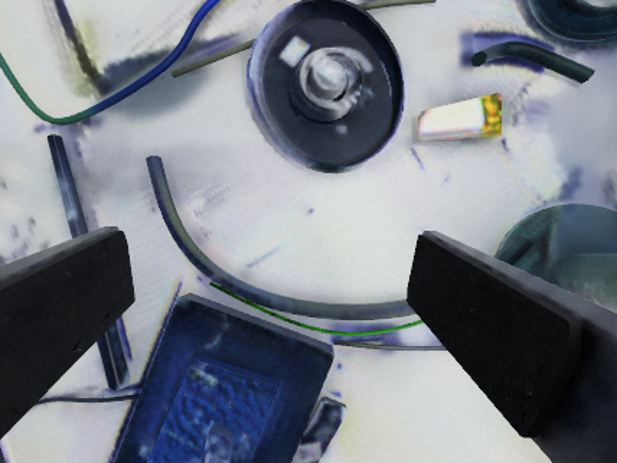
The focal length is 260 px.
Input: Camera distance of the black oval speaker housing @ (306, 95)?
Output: 13.7cm
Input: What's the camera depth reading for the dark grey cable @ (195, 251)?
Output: 13.4cm
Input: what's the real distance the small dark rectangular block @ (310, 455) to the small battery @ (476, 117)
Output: 19.0cm
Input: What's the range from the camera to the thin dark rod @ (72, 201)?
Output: 13.6cm
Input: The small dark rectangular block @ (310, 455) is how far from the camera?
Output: 13.1cm
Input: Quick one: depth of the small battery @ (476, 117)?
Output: 13.9cm
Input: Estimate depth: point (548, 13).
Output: 14.8cm
